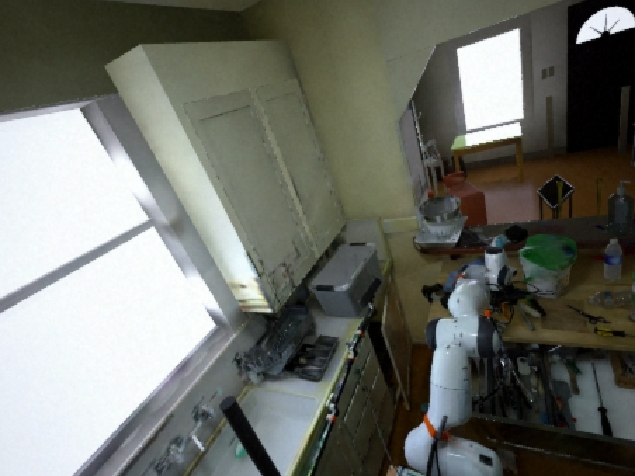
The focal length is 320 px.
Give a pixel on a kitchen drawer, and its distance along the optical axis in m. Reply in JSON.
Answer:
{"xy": [356, 410], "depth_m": 1.660}

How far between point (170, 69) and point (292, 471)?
1546 mm

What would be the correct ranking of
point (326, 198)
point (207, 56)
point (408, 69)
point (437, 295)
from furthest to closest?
point (326, 198), point (437, 295), point (408, 69), point (207, 56)

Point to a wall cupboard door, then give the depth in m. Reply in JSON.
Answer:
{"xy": [218, 121], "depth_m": 1.366}

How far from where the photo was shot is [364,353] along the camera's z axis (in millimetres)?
1802

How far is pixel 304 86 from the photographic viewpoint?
1.908 meters

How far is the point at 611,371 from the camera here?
121.9cm

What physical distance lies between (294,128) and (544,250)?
1441 mm

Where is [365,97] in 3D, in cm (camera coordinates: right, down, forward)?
(28.6, -79.6, 177.3)

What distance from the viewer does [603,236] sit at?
1.436m

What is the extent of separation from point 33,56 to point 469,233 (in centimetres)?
206.7

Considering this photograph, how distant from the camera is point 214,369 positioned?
1.520 meters

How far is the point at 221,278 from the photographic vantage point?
63.33 inches

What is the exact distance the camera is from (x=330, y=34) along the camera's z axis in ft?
5.554

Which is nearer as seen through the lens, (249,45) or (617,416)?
(617,416)

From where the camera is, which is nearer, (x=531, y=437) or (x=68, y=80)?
(x=531, y=437)

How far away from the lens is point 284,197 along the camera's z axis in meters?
1.696

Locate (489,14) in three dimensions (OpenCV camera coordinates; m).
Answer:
(0.774, -0.996, 1.341)

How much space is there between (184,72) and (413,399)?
2341 millimetres
